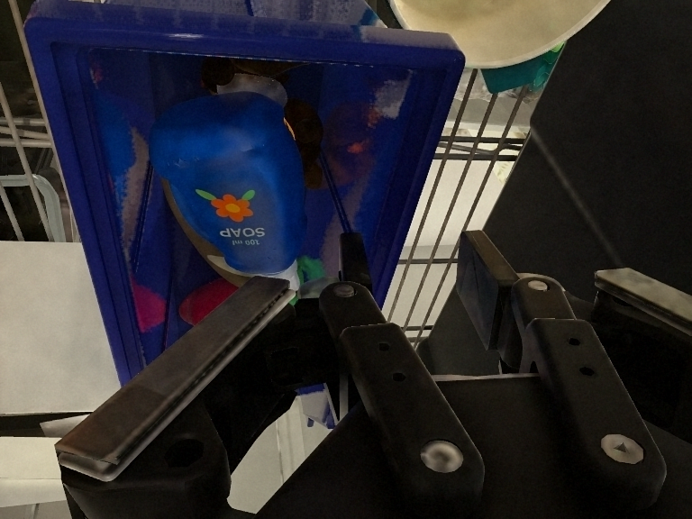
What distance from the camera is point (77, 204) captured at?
0.191m

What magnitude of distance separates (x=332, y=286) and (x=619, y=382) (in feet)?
0.209

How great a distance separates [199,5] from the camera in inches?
7.72

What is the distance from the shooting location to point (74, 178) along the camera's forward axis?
0.184m

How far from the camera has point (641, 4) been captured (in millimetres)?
279

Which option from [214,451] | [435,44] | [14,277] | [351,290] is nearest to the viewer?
[214,451]

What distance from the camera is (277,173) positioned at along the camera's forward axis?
0.252m

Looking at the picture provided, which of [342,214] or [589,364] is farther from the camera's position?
[342,214]

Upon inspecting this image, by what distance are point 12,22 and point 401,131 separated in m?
0.607

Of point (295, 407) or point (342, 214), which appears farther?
point (295, 407)

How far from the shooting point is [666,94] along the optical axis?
0.245 meters

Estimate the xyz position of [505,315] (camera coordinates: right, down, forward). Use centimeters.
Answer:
(4.1, 1.5, 13.5)

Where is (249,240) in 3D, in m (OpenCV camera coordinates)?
(-0.052, -0.010, 0.279)

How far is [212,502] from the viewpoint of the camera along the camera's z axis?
7.7 centimetres

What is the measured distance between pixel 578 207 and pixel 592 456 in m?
0.265

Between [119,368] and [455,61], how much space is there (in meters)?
0.217

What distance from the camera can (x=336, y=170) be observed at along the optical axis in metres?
0.296
